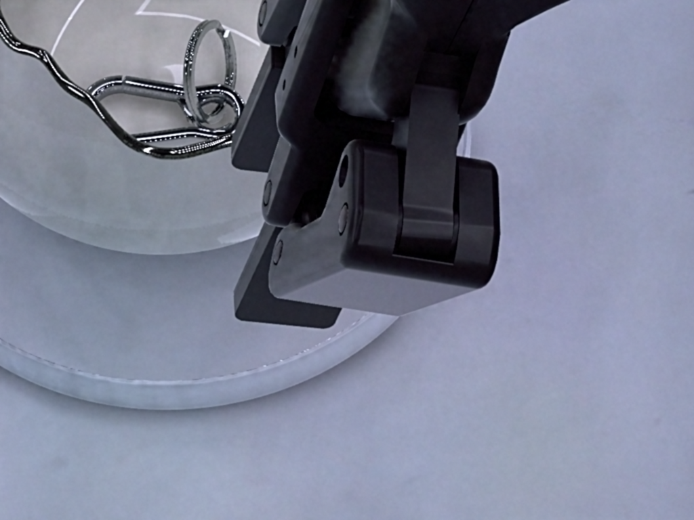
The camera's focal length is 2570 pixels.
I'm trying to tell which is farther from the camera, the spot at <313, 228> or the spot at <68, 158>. The spot at <68, 158>.
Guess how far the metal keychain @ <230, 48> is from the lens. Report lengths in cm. About 73.1 centimeters.
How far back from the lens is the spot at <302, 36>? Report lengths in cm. About 47.0 centimeters.
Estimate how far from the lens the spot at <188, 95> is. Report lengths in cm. About 71.2 centimeters.
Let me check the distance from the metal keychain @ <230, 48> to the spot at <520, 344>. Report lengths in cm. About 11.8 centimeters.
